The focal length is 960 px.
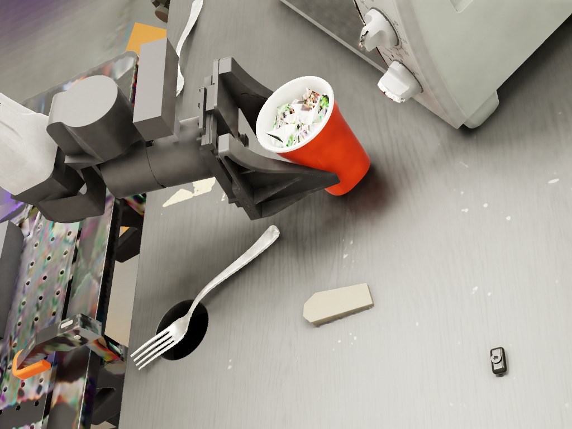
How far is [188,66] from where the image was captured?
1147mm

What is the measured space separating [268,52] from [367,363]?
424 mm

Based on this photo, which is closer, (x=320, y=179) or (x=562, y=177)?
(x=562, y=177)

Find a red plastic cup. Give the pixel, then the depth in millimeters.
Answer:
(337, 148), 848 millimeters

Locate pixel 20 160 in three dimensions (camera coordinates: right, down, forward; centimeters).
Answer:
(-23.4, -4.8, 84.9)

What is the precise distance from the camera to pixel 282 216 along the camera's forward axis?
934 millimetres

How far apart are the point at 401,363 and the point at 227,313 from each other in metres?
0.201

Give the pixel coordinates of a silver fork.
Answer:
(182, 329)

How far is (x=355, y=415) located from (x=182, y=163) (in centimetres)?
26.7

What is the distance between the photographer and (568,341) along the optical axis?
70.8cm

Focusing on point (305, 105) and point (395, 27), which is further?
point (305, 105)

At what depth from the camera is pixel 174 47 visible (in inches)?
46.56

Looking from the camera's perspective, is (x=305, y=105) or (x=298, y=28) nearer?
(x=305, y=105)

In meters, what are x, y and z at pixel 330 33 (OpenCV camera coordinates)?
(0.045, -0.184, 0.981)

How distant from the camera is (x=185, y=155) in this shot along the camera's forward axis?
2.799 feet

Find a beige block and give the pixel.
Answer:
(322, 305)

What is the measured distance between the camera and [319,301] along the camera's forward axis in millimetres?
846

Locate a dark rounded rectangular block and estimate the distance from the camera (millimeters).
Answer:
[497,357], 726 millimeters

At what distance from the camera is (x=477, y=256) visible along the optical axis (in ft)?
2.588

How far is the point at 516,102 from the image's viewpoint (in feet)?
2.785

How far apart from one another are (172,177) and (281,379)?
204 millimetres
